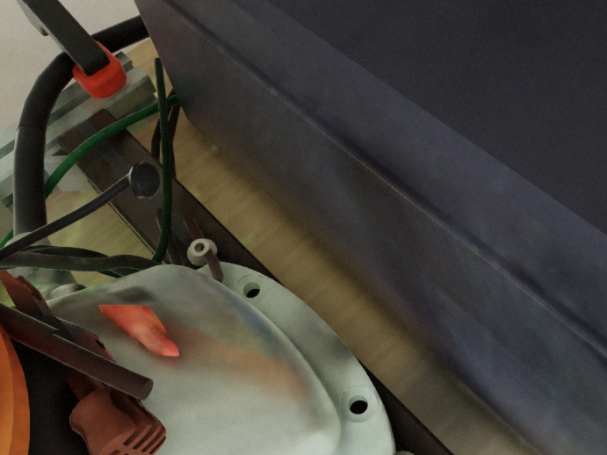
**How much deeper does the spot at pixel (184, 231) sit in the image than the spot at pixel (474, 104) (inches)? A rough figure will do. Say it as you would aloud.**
seven inches

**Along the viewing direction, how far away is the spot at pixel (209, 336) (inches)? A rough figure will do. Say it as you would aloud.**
ten inches

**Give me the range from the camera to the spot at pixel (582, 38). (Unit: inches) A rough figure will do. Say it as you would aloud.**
nine inches

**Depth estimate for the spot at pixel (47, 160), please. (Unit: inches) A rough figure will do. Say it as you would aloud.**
eighteen inches

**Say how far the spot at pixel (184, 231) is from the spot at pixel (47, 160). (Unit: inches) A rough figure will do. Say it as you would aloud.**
five inches

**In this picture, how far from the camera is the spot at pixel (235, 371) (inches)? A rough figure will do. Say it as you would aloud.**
ten inches

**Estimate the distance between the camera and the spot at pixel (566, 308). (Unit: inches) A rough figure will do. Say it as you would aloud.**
nine inches

